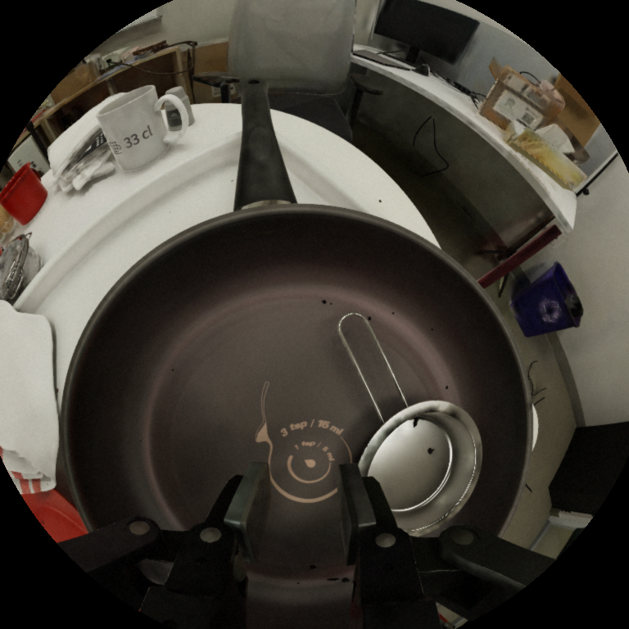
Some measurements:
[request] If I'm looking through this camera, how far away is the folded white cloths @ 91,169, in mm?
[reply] 182
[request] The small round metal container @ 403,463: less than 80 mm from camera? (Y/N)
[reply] N
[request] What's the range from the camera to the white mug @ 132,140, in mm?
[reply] 170
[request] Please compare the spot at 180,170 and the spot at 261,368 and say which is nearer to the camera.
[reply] spot at 261,368
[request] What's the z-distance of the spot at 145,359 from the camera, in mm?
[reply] 133
